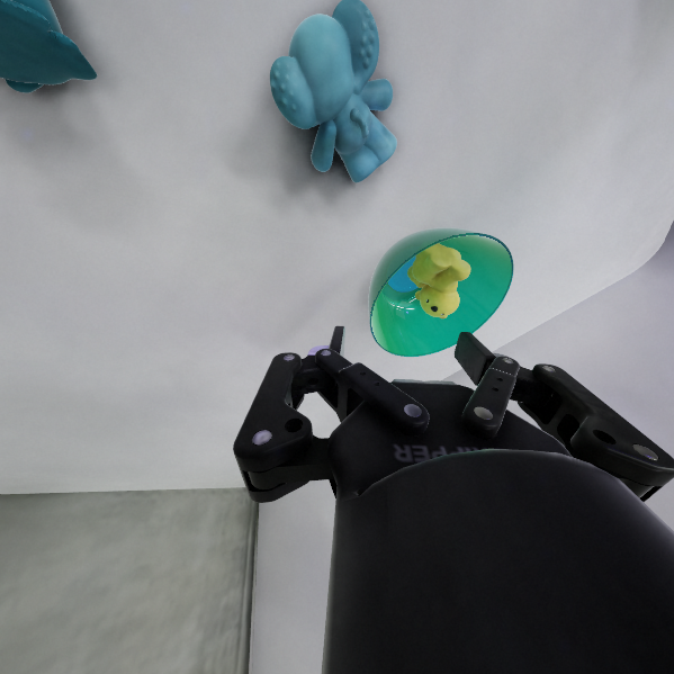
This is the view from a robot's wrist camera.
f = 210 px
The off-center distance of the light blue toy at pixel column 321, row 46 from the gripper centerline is 2.1 inches to the left.
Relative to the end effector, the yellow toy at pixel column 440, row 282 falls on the right.
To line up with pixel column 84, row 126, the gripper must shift left.
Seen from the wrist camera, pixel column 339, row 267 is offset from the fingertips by 2.2 inches to the left.
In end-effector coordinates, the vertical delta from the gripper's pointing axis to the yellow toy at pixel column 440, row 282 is 0.8 inches up.
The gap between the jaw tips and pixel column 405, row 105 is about 7.0 inches.
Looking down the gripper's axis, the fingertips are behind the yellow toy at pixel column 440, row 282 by 3.5 inches.
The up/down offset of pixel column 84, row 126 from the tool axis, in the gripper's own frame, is 5.2 inches up.
